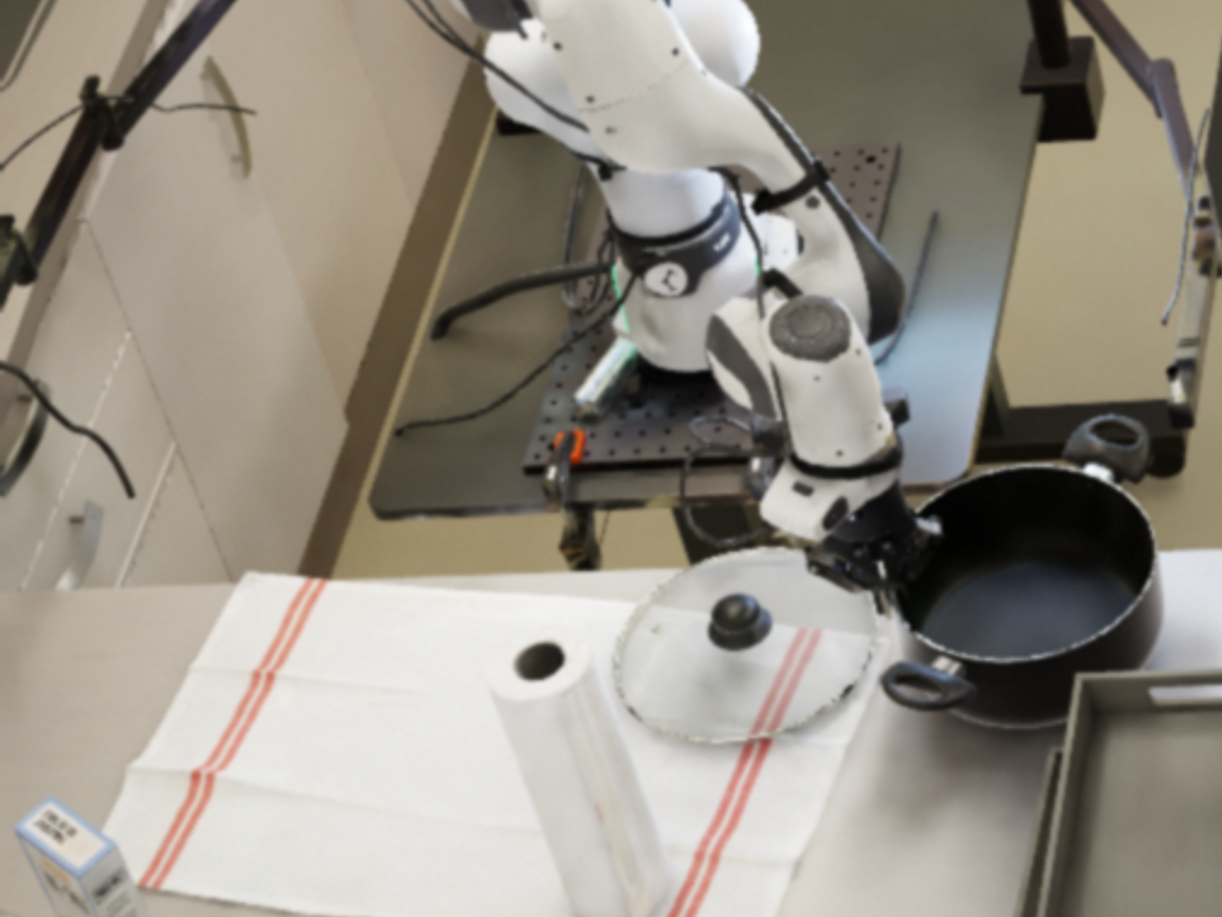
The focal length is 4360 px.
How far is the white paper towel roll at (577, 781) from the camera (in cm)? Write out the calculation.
Real size ≈ 9.4 cm
Opposite edges: (530, 800), (633, 761)
Size in the image = √((633 − 530)² + (800 − 761)²) = 110 px
Depth = focal length × real size ÷ size in the image = 4360 × 9.4 ÷ 110 = 372.6 cm
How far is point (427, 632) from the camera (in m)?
4.101
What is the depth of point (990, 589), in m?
3.975
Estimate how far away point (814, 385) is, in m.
3.632
